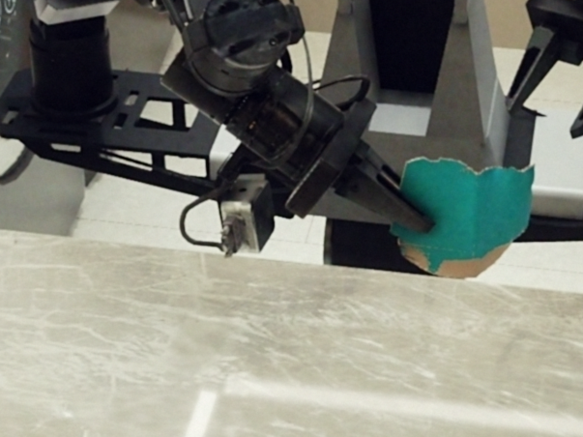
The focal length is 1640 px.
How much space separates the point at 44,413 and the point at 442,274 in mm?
290

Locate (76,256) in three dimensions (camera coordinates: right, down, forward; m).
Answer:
(-0.163, 0.029, 1.241)

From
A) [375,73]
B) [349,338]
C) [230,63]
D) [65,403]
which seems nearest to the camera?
[230,63]

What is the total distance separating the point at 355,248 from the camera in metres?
1.637

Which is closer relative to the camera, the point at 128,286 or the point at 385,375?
the point at 385,375

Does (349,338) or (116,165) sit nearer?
(349,338)

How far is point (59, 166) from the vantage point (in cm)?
275.1

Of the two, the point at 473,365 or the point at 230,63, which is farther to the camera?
the point at 473,365

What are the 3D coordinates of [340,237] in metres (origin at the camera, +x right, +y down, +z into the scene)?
(0.049, 0.019, 1.636)

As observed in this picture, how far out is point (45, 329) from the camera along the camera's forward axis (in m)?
1.157

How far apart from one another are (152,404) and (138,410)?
1.1cm

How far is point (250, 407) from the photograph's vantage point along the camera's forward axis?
3.562 ft

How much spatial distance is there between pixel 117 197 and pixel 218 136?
4.769 ft

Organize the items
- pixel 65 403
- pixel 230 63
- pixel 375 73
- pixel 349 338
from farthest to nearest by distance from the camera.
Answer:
pixel 375 73, pixel 349 338, pixel 65 403, pixel 230 63

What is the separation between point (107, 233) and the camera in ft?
9.574

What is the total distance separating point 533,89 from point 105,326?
13.79 inches

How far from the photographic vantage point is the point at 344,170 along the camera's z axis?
1105 mm

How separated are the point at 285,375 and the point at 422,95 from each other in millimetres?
532

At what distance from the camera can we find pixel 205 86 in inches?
42.07

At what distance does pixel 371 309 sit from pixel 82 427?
24.1 cm

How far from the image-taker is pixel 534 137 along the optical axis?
1594 mm

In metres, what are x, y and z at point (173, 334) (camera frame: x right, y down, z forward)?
(-0.083, 0.082, 1.156)

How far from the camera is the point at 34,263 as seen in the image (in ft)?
4.039
